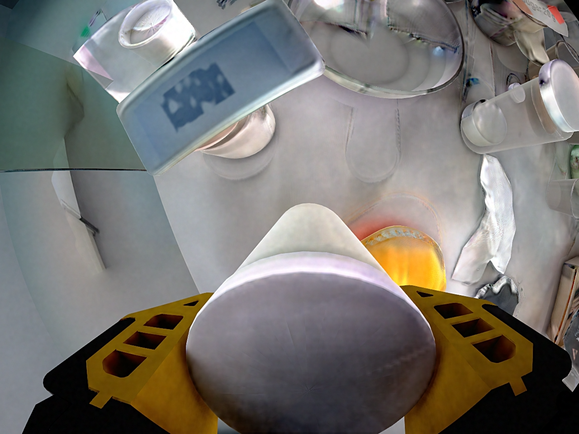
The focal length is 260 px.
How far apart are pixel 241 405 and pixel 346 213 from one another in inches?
10.51

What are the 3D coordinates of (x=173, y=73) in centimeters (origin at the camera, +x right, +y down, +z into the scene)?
(-8.9, -11.0, 16.0)

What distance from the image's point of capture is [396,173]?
0.958ft

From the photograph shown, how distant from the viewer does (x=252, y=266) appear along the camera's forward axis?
0.061 m

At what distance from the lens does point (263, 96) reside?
15.9cm

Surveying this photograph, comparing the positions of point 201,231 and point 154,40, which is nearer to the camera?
point 154,40

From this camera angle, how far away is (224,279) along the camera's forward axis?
32.9 centimetres

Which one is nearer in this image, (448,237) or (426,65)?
(426,65)

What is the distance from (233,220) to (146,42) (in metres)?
0.227

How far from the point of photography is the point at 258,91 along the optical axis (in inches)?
6.24

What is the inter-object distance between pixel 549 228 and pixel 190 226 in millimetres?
586

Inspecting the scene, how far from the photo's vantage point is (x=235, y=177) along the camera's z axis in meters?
0.308

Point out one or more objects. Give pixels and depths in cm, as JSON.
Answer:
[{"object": "flat rectangular slab", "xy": [168, 127], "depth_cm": 16.7}, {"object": "tall translucent jar", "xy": [532, 125], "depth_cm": 14.7}, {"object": "crumpled white tissue", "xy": [489, 240], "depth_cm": 27.0}]

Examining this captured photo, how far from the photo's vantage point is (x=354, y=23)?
10.31 inches

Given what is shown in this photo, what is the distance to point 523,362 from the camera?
0.031m

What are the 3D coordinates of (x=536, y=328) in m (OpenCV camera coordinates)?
(0.495, 0.224, 0.304)

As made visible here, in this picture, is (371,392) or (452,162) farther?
(452,162)

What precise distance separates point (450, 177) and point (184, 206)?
0.354 metres
